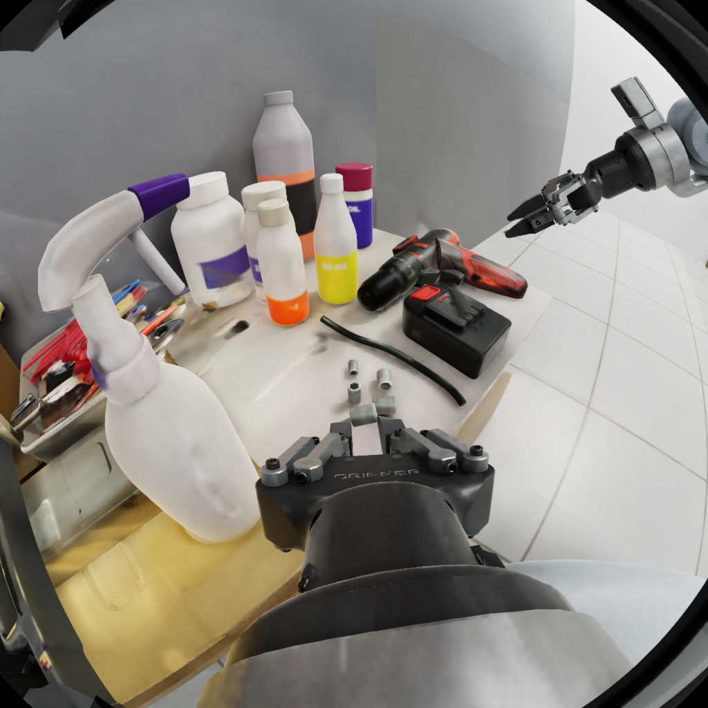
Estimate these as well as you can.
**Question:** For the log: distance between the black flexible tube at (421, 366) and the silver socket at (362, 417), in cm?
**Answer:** 10.9 centimeters

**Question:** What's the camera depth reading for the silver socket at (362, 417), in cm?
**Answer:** 22.2 centimeters

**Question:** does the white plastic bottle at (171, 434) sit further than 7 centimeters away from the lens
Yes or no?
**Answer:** yes

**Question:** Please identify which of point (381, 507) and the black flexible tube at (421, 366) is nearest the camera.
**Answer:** point (381, 507)

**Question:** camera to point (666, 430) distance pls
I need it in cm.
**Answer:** 54.2 centimeters

